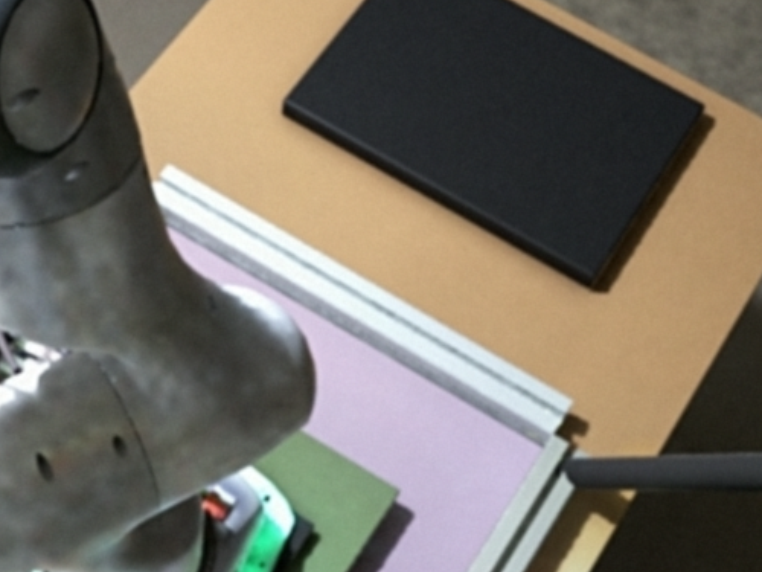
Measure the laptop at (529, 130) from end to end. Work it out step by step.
True size: about 34.0 cm
Edges: (343, 24), (648, 198)
Apparent size = sqrt((648 - 343)^2 + (198 - 24)^2) = 351 px
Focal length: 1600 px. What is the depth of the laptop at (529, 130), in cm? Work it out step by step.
Depth = focal length * true size / apparent size = 1600 * 34.0 / 351 = 155.0 cm
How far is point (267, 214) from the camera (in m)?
1.49
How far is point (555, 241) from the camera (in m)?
1.47
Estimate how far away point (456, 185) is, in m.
1.49
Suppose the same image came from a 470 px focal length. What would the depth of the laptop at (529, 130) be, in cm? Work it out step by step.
Depth = focal length * true size / apparent size = 470 * 34.0 / 351 = 45.5 cm
